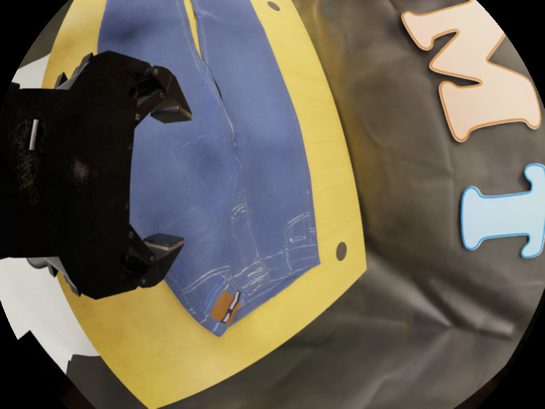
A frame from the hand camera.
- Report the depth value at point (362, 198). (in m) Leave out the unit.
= 0.635
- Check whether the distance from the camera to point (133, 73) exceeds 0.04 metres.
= yes
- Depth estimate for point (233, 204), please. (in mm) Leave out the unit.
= 336
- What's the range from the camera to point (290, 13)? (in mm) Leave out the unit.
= 523
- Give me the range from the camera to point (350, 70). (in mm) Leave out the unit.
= 489
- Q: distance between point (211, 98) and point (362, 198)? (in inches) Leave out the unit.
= 21.9
